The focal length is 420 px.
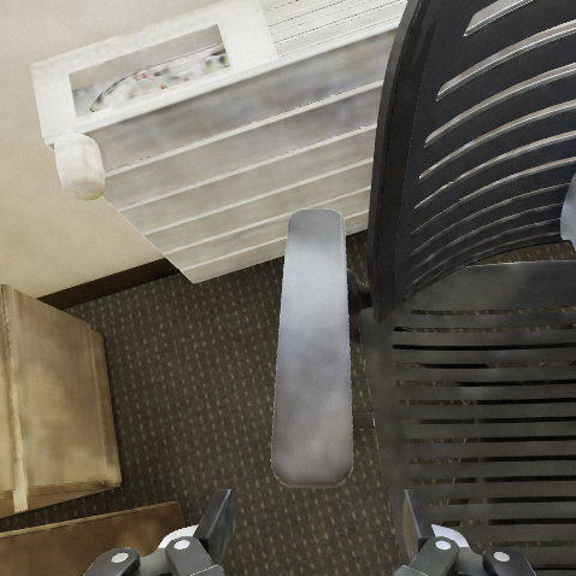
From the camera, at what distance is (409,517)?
0.152 metres

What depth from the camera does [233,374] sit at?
106.6 centimetres

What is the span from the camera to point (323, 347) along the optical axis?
289 mm

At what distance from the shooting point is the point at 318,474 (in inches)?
9.39

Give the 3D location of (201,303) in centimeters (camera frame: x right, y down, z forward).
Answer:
(-20.6, 7.2, 116.5)

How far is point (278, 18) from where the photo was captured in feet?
2.049

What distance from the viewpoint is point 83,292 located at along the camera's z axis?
1.193 metres

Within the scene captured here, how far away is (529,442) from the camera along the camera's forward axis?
0.487m

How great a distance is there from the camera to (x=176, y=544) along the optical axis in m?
0.137

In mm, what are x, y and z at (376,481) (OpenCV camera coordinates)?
(218, 465, 883)

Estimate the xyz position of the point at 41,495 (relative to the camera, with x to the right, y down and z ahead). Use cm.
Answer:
(-45.5, 41.4, 79.4)

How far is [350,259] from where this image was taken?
44.29 inches
